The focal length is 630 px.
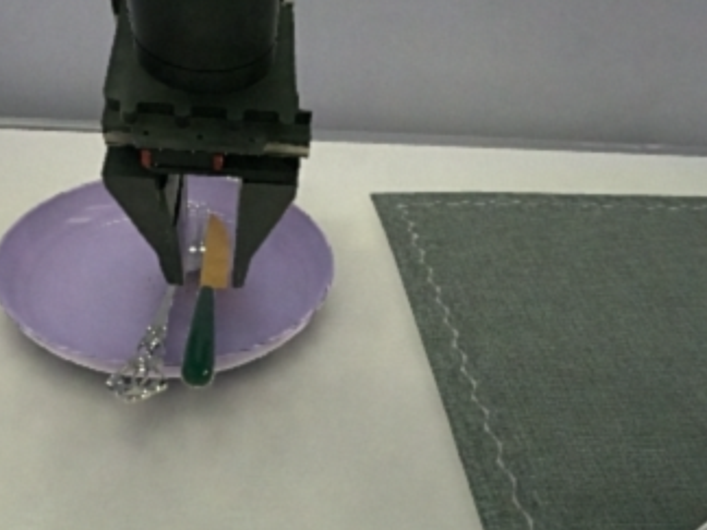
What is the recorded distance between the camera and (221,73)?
243mm

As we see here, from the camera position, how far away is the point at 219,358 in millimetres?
304

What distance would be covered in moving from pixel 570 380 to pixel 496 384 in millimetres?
47

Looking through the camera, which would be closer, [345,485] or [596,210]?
[345,485]

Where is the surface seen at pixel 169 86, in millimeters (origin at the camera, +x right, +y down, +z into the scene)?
(-72, -68, 248)

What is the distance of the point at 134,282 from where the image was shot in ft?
1.26

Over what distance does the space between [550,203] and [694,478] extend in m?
0.28

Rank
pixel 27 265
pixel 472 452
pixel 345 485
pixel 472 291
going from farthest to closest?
pixel 472 291 > pixel 27 265 > pixel 472 452 > pixel 345 485

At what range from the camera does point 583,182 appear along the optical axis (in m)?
0.59

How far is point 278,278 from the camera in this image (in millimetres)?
407

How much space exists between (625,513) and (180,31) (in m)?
0.28

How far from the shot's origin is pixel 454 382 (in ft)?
1.15

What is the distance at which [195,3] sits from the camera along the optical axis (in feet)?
0.72

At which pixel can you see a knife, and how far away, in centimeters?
[219,251], 39.8 centimeters

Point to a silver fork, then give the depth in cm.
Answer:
[153, 332], 31.4 cm

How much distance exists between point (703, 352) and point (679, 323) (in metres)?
0.03

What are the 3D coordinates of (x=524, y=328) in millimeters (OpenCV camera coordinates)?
(107, 42, 402)

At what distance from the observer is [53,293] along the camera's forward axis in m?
0.36

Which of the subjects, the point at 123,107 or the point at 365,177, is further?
the point at 365,177
